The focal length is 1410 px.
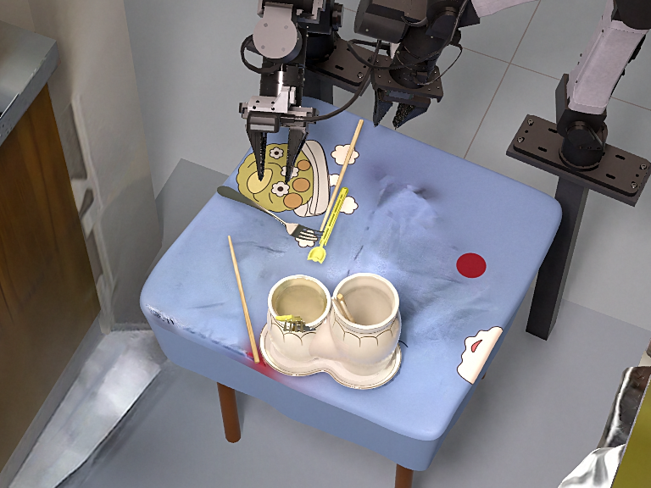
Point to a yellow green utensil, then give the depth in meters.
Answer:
(319, 255), 2.047 meters

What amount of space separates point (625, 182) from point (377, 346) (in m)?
0.516

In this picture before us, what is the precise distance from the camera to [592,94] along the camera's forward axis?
197.5 centimetres

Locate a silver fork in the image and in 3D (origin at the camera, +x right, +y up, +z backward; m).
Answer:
(230, 193), at (-0.141, 0.075, -2.106)

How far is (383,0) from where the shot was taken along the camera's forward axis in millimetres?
1870

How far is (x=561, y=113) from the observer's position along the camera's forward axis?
6.607 feet

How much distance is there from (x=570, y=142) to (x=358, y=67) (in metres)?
0.369

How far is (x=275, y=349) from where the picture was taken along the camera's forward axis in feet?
6.415

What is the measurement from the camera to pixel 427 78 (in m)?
1.968

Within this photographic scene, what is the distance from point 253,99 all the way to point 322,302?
0.300 metres

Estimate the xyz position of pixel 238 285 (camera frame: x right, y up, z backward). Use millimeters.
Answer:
(-124, -59, -2018)

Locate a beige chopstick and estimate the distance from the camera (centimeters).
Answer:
[347, 159], 213.6 centimeters

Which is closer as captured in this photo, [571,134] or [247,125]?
[247,125]

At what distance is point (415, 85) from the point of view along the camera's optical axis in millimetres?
1964

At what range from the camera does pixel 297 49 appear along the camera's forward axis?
1810 mm

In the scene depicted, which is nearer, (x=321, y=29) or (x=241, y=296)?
(x=241, y=296)

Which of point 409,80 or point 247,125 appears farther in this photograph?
point 409,80

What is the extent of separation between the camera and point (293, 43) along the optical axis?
5.842 ft

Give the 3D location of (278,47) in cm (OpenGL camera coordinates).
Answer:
(-6.0, 24.8, -178.2)

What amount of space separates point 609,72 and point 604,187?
233 millimetres
